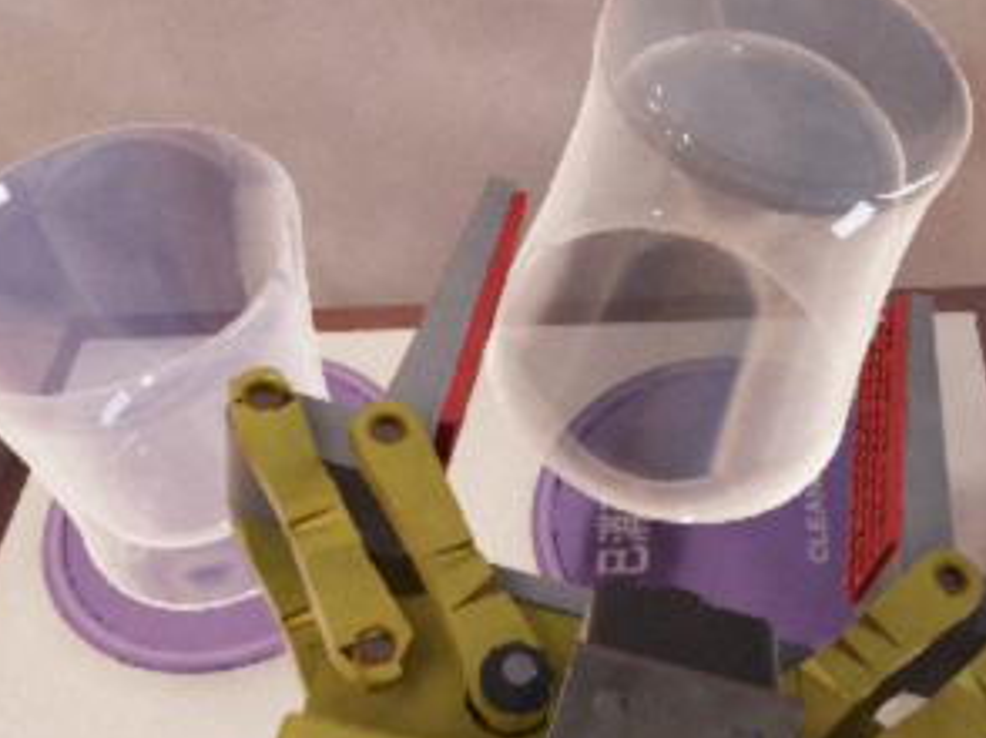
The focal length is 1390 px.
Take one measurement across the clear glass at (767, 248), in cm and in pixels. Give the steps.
Actual size ≈ 6.0 cm
Edge pixels: (556, 174), (886, 291)
Apparent size = √((886 − 556)² + (291 − 174)²) = 350 px
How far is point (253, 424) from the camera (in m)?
0.209
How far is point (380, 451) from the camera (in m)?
0.211
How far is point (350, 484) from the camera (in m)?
0.217
